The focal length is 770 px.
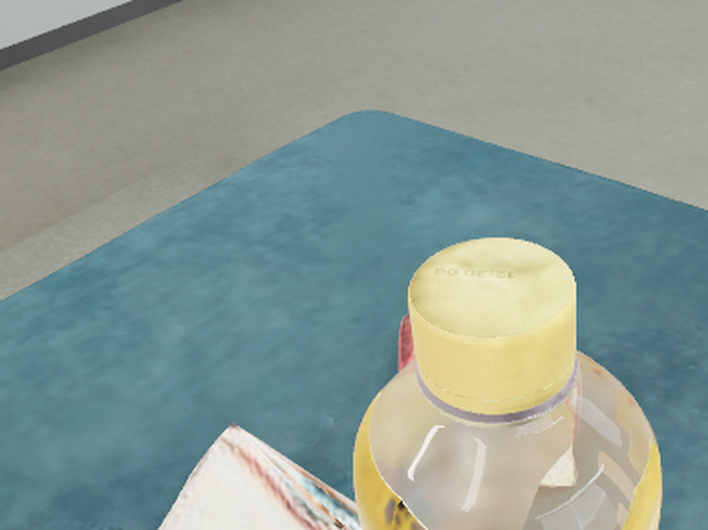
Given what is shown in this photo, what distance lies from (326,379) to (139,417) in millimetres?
108

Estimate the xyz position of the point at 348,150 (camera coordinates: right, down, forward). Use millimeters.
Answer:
(-4, -98, 664)

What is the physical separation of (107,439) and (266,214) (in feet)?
0.750

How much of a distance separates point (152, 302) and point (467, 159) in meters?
0.270

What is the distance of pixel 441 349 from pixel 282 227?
1.491 ft

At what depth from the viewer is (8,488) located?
16.11 inches

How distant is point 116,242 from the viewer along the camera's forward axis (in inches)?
23.62

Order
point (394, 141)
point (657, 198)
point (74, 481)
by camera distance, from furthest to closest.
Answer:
point (394, 141) → point (657, 198) → point (74, 481)

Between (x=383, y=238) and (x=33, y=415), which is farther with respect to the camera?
(x=383, y=238)

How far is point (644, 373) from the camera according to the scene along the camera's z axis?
40.1 centimetres

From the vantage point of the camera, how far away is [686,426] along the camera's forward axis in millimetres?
369

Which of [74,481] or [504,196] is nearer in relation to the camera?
[74,481]

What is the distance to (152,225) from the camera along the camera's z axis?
612 mm

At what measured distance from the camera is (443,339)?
13.0 centimetres

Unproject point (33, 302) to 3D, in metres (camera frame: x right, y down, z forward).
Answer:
(-0.226, 0.027, 0.550)

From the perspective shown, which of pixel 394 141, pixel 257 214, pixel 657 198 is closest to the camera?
pixel 657 198

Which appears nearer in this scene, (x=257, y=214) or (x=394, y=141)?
(x=257, y=214)

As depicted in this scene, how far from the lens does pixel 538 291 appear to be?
0.133 metres

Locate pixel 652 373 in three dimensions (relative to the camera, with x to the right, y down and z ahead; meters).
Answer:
(0.158, 0.058, 0.400)

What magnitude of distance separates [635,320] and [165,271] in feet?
1.055

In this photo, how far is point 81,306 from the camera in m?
0.537

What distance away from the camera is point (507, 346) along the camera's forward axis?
4.96 inches

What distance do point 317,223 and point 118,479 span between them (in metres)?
0.244
